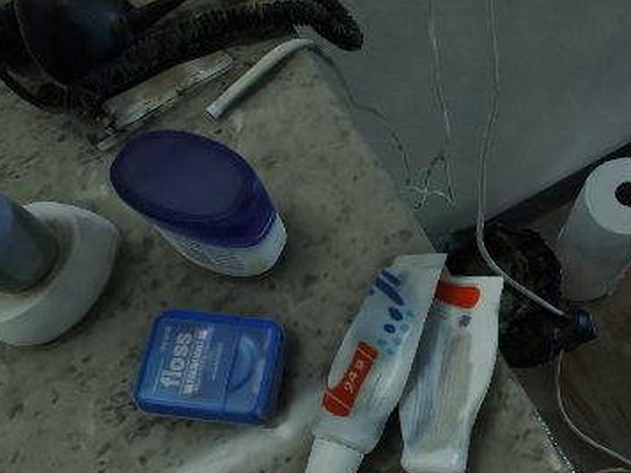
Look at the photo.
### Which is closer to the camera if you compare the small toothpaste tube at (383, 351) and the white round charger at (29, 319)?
the small toothpaste tube

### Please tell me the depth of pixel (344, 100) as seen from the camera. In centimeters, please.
60.6 centimeters

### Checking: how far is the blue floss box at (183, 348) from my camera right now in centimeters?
23.3 centimeters

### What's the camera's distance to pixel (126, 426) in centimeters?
24.3 centimeters

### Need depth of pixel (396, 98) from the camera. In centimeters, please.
63.8 centimeters

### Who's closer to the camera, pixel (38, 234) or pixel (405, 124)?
pixel (38, 234)

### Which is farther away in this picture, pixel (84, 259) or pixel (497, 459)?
pixel (84, 259)

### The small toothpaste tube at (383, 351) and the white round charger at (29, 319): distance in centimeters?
13.6 centimeters

